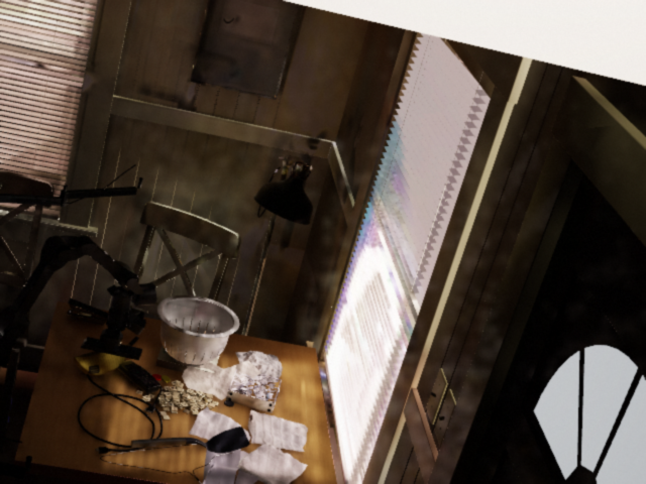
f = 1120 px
[request] Work out whether the floor lamp @ (289, 203) or the pale grey cloth @ (226, 475) is the more distant one.
[reply] the floor lamp
[request] So how far away from us is the white napkin @ (264, 429) in this picture?
[reply] 3.39 m
[request] Length of the straight line joining the white napkin @ (264, 429) and the point at (291, 215)?
[reply] 0.70 m
